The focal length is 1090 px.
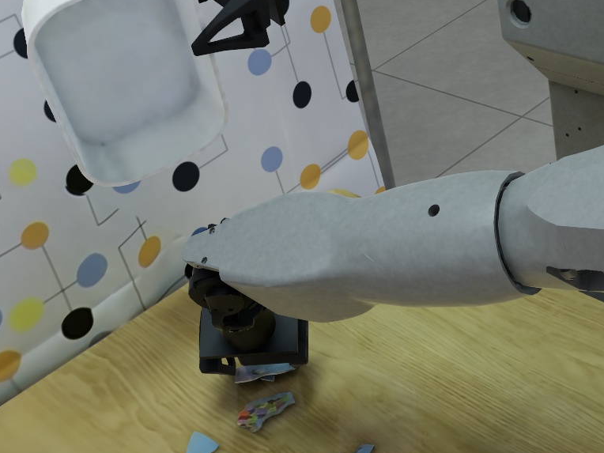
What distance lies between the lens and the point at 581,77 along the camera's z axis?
1.068 metres

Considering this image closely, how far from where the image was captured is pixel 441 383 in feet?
3.762

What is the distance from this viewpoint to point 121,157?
1.174m

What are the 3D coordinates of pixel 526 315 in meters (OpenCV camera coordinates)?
(0.248, 0.098, 1.204)

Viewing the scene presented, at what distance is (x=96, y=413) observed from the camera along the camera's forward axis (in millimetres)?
1231

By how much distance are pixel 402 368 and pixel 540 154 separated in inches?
69.08

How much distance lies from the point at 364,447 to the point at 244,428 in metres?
0.140

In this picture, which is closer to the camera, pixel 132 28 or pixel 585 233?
pixel 585 233

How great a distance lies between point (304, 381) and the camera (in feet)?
3.928

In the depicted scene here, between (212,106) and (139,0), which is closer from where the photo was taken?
(139,0)

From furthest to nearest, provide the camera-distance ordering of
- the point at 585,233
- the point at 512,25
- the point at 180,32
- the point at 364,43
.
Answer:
the point at 364,43
the point at 180,32
the point at 512,25
the point at 585,233

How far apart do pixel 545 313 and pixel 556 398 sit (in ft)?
0.430

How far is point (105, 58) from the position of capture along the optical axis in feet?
3.641

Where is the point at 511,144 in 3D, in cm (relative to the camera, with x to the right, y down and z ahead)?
(55.7, -21.8, 289.4)

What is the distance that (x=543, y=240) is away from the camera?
765 mm

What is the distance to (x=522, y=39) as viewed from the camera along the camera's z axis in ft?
3.456

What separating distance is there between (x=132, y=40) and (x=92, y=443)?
437 millimetres
